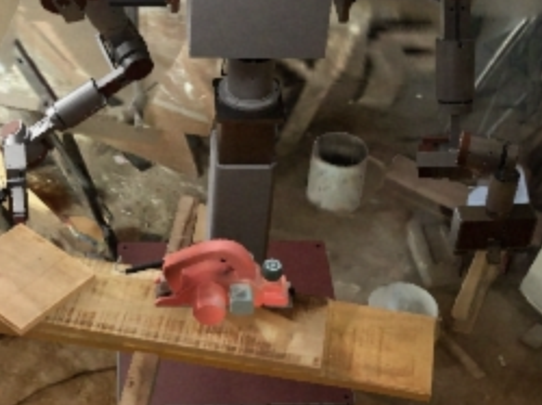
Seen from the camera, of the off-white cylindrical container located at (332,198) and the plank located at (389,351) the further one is the off-white cylindrical container.
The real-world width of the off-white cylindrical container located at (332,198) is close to 0.17 m.
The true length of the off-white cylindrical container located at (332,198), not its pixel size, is 0.27 m.
